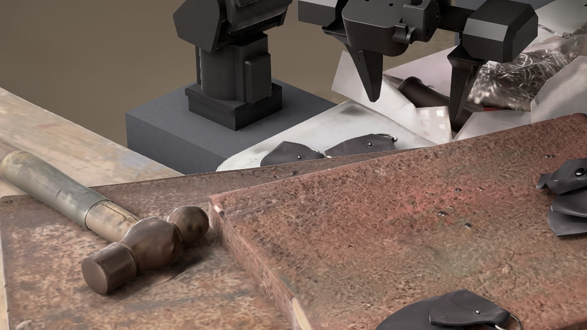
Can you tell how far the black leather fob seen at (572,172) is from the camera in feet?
4.9
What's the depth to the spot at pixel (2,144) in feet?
5.2
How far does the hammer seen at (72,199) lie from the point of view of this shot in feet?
5.0
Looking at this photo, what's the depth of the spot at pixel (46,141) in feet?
5.5
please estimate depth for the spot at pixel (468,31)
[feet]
4.9
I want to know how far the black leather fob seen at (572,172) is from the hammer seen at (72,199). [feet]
1.3
